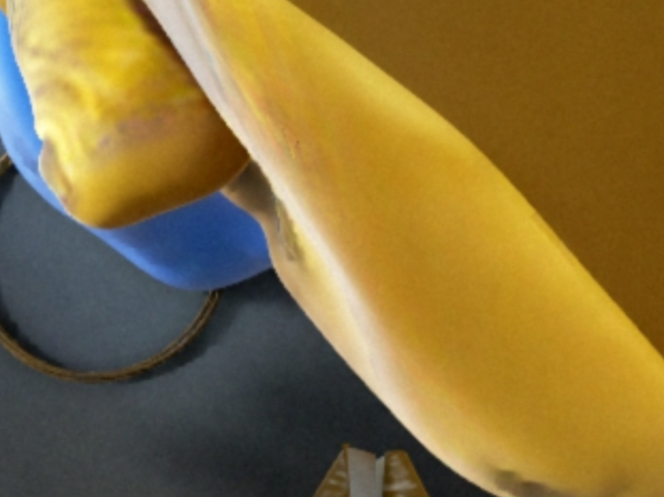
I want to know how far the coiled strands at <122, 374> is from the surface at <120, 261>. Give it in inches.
2.1
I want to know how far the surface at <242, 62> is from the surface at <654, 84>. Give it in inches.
1.8
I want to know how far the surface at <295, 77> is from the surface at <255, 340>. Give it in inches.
14.9
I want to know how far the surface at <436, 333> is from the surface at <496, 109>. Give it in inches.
1.3
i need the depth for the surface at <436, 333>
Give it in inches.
4.9
